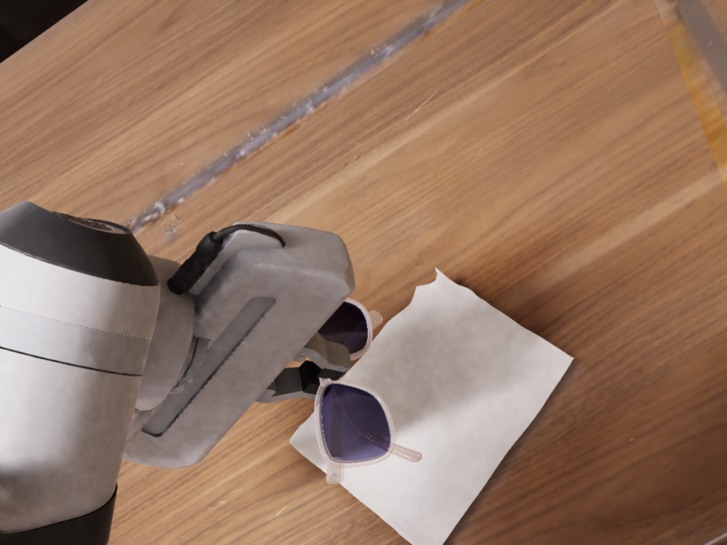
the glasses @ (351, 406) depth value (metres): 1.0
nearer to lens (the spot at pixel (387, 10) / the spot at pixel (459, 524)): spot at pixel (459, 524)
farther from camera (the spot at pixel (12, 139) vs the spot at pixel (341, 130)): spot at pixel (12, 139)
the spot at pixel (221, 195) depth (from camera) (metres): 1.3
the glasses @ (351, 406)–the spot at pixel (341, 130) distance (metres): 0.3
